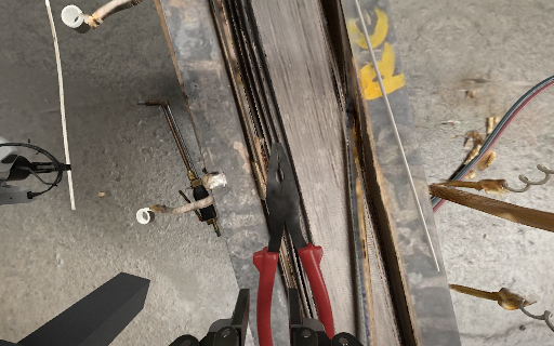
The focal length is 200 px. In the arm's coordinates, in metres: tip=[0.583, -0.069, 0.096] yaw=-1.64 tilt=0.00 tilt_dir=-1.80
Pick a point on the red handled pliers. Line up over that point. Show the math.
Red handled pliers: pixel (280, 209)
Where the gripper would land: (269, 295)
Offset right in the picture ≈ 0.008 m
Offset up in the picture ≈ 0.068 m
Picture right, in the arm's axes = (cos(yaw), sin(yaw)) = (cos(-1.64), sin(-1.64)) = (-0.069, -0.998)
Picture up, in the arm's axes = (-sin(yaw), cos(yaw)) = (0.998, -0.069)
Move = offset right × picture right + offset up × picture up = 0.008 × (-0.069, -0.998) + 0.068 × (0.998, -0.069) = (0.067, -0.013) m
New position = tip + move = (0.583, -0.069) + (0.067, -0.013) = (0.650, -0.082) m
Distance to move = √(0.067² + (-0.013)²) = 0.068 m
Lined up before the move (within 0.02 m)? 0.068 ≥ 0.02, so no
